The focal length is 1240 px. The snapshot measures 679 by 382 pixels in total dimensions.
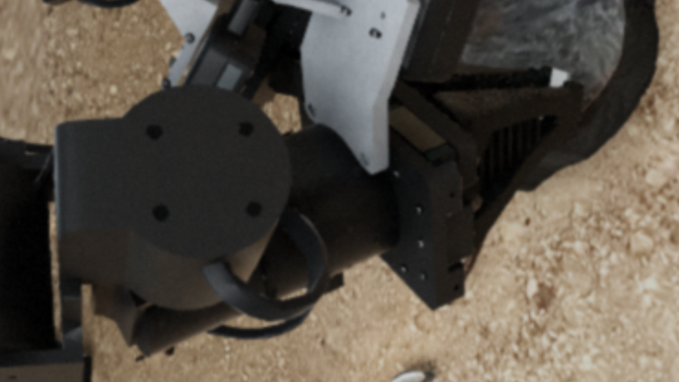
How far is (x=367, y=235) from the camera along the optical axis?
46.5 centimetres

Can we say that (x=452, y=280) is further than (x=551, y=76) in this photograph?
No

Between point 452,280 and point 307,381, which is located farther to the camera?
point 307,381

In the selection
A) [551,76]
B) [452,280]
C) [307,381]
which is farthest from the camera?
[307,381]

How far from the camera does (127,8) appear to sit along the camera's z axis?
0.905 meters

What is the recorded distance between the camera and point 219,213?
1.210 ft

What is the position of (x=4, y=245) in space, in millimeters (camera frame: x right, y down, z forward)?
(-117, 19, 425)

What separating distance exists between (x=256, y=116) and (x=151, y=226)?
0.049 metres

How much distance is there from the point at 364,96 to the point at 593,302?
17.5 centimetres

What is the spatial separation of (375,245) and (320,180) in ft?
0.117

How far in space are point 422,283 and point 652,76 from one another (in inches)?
5.81

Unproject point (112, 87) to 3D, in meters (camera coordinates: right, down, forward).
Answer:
(-0.168, -0.077, 0.913)

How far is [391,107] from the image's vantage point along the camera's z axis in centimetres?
47.2

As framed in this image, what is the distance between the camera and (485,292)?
60.5 cm

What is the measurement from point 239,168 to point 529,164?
173 mm

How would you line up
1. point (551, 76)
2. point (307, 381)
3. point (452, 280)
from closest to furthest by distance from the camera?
1. point (452, 280)
2. point (551, 76)
3. point (307, 381)

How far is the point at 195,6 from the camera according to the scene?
1.697 feet

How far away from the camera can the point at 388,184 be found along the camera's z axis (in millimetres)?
463

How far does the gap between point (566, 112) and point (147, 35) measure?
17.66 inches

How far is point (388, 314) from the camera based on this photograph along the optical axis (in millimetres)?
659

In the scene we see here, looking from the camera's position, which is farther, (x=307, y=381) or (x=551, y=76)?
(x=307, y=381)

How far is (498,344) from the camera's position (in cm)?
59.2

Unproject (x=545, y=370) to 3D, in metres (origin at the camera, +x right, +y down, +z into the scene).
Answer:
(0.093, 0.081, 0.566)
